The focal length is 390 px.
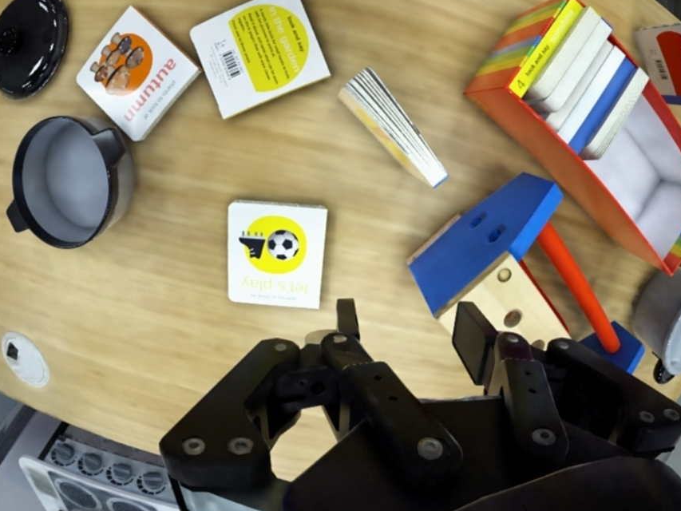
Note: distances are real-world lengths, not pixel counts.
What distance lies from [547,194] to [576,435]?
229 millimetres

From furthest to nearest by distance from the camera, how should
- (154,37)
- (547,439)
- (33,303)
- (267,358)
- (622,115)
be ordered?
(33,303) > (154,37) > (622,115) > (267,358) > (547,439)

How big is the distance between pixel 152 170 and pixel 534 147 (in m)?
0.355

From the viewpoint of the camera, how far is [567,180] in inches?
12.74

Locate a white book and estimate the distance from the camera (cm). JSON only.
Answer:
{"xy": [381, 104], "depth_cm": 23.3}

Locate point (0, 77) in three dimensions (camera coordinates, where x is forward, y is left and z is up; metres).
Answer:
(0.270, 0.362, 0.192)

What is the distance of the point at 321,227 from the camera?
350 millimetres

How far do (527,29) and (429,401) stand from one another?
0.295 m

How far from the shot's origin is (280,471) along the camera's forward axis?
48.2cm

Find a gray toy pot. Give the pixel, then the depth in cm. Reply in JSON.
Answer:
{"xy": [77, 164], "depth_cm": 32.7}

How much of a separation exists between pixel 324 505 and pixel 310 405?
5.7 cm

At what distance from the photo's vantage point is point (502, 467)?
0.226ft

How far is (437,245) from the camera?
1.144 feet

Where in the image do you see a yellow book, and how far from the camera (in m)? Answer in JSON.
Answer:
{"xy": [560, 23], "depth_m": 0.218}

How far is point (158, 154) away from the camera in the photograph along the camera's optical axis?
13.09 inches

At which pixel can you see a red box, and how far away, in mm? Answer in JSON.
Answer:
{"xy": [643, 210], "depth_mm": 360}

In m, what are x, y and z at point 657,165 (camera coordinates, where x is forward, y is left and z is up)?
(0.332, -0.361, 0.104)

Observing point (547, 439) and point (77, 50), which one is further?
point (77, 50)

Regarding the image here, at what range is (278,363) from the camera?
0.105 m

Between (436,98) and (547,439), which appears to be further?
(436,98)

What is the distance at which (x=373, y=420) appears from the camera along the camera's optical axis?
0.082 meters
